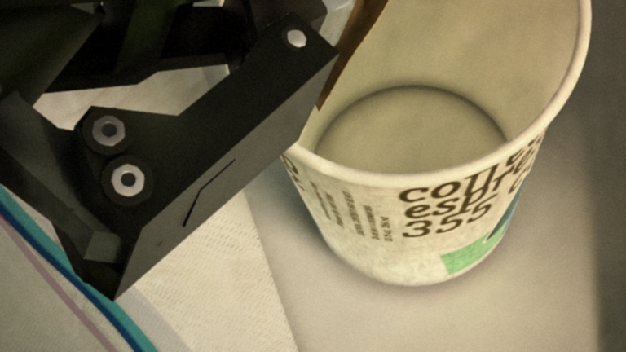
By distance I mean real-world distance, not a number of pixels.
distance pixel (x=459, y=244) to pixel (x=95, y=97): 0.126 m
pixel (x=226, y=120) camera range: 0.359 m
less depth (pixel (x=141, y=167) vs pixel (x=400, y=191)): pixel (x=141, y=167)
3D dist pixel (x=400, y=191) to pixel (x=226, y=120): 0.130 m
